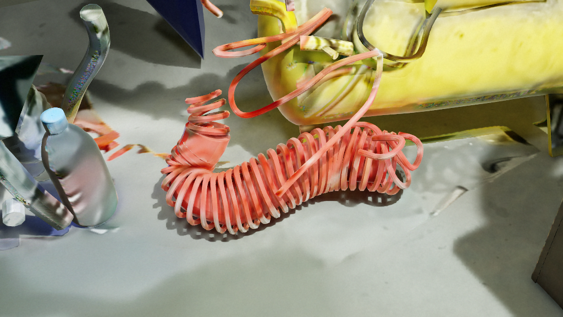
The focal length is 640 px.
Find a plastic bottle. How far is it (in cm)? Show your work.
Position in the image: (79, 187)
Edges: (50, 178), (101, 153)
Apparent size = √((101 - 50)² + (178 - 153)²) = 57 px
Physical size ≈ 8.4 cm
Distance = focal length × physical size / apparent size = 640 × 8.4 / 57 = 94.3 cm
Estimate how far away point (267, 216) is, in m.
1.031
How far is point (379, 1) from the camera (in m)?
0.940
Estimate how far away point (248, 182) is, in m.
0.984
